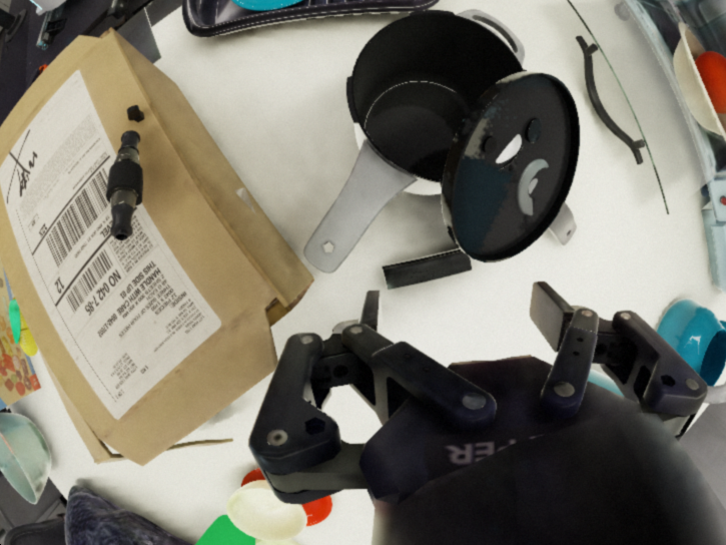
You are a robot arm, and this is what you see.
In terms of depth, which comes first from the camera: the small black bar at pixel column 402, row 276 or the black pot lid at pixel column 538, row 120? The black pot lid is the nearer one.
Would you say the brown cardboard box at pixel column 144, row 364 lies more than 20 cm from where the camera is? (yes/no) No
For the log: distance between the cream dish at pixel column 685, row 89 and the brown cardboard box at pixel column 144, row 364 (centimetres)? Roughly 50.8 cm in a straight line.
